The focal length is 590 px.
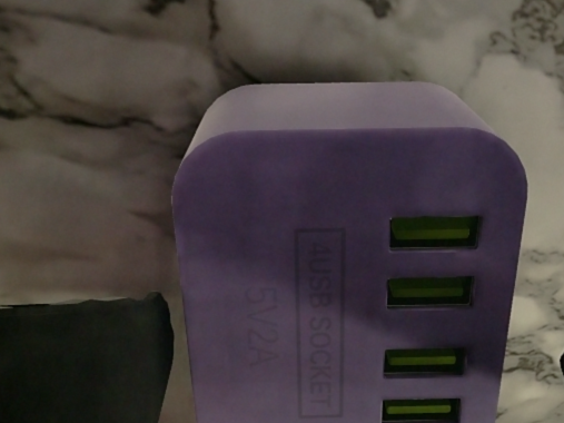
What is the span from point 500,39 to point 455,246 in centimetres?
6.4

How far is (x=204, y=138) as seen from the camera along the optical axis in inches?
3.14

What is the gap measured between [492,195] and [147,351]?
0.054m

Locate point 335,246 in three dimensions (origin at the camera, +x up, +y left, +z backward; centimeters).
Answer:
(-0.5, -0.8, -8.3)

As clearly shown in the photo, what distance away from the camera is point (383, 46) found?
0.117m

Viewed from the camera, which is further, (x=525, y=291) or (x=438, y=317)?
(x=525, y=291)

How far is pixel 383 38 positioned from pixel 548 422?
0.136m

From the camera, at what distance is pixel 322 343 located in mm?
89

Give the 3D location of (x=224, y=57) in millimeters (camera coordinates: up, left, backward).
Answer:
(27, 10, -106)

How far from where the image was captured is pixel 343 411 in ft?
0.306

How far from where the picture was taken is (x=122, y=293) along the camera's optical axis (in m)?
0.114

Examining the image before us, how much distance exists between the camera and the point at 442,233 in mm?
83

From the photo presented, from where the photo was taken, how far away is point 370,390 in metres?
0.092

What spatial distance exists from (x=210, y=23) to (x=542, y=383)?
142 mm

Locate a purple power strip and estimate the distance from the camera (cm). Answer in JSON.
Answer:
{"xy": [402, 214], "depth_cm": 8.1}

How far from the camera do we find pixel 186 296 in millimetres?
86

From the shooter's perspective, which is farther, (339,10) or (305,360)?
(339,10)

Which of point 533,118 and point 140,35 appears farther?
point 533,118
